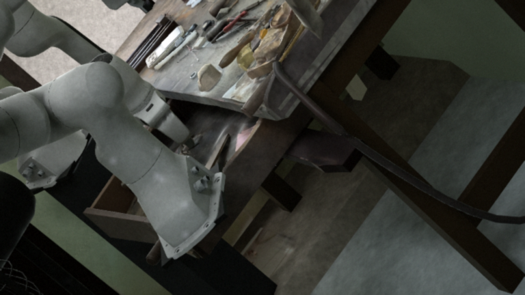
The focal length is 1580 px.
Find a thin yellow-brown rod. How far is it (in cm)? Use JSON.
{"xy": [293, 40], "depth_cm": 320.9}
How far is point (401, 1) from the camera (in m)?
3.318
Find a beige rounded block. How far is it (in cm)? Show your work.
Location: (207, 76)
Edges: (199, 71), (213, 85)
Size in the image = √((213 - 199)² + (85 - 71)²) = 20 px
Actual size ≈ 4.6 cm
Distance from the camera = focal length × actual size / size in the image = 1580 × 4.6 / 20 = 363.4 cm
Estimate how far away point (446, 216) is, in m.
3.412
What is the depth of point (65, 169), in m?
3.846
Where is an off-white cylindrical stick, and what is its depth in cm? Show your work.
Location: (184, 44)
Edges: (155, 70), (197, 31)
Size in the image = √((197 - 155)² + (70 - 31)²) = 57 px
Actual size ≈ 14.2 cm
Distance from the camera = focal length × actual size / size in the image = 1580 × 14.2 / 57 = 393.6 cm
